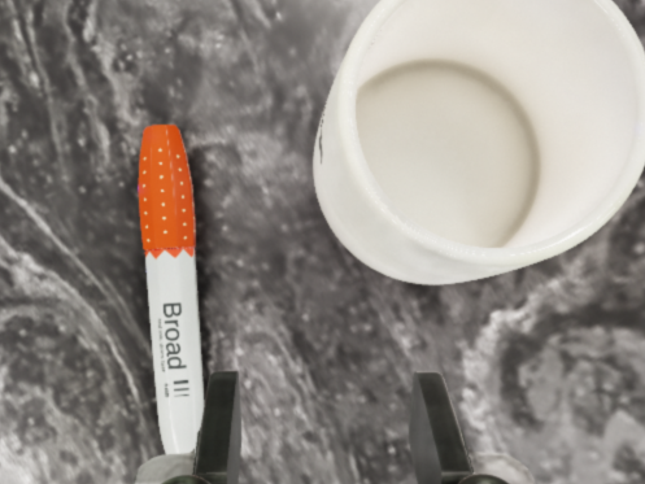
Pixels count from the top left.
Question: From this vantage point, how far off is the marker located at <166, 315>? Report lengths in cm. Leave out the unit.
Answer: 27.5

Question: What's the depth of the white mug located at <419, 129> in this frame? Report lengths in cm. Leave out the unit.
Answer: 29.2

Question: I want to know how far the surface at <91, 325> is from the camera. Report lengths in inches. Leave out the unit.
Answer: 11.4

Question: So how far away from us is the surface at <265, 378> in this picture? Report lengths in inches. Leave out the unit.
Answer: 11.4

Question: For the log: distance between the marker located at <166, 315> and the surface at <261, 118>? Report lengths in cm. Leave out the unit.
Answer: 9.4

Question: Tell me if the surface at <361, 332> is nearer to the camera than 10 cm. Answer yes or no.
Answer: No.

